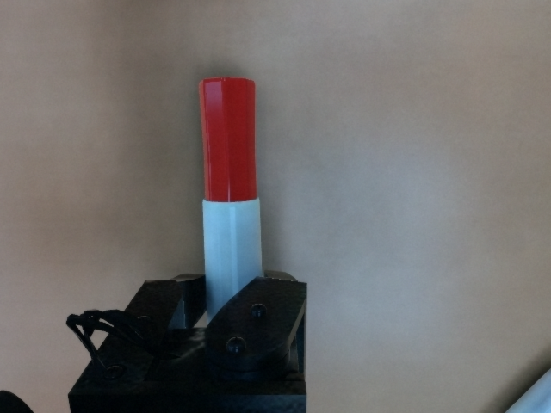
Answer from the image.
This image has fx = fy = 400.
| viewer distance to point column 390, row 171 | 0.138 metres |
| distance from point column 343, row 227 to point column 240, row 50 | 0.070 metres |
| depth to point column 164, row 144 | 0.138 metres |
